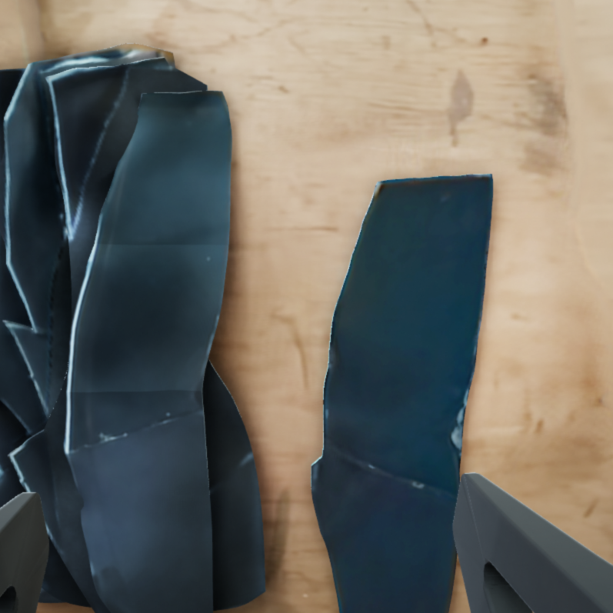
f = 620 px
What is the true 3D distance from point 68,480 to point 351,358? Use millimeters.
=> 114 mm
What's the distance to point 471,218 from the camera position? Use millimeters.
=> I'd estimate 223 mm.
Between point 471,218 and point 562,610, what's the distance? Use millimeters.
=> Close to 164 mm.
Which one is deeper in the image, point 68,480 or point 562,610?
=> I think point 68,480.
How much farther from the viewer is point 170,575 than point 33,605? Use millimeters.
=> By about 130 mm.
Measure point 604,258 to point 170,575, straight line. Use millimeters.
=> It comes to 201 mm.
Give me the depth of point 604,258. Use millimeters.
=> Its depth is about 231 mm.
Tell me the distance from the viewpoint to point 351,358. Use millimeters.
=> I'd say 235 mm.
